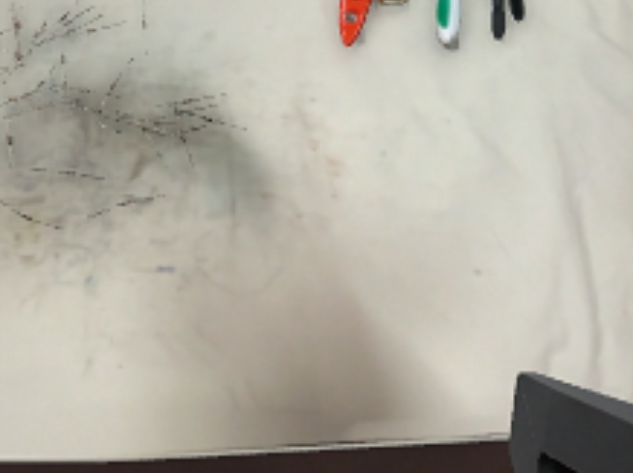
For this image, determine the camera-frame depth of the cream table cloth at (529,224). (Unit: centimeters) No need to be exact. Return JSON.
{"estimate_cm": 74}
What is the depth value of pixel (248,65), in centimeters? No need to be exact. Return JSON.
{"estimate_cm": 79}
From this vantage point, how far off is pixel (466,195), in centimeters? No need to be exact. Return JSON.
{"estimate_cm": 75}
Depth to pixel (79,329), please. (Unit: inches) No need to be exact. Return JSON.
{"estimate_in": 27}
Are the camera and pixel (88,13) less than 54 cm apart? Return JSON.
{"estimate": false}
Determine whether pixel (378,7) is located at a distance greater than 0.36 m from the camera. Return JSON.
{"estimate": true}
